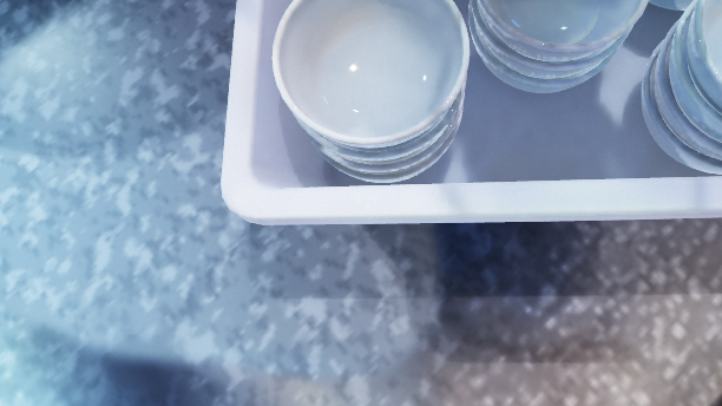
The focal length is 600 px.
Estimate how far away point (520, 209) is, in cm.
31.9
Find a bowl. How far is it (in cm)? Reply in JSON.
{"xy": [378, 77], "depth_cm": 38.4}
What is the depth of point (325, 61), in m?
0.384
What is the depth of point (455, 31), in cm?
34.9
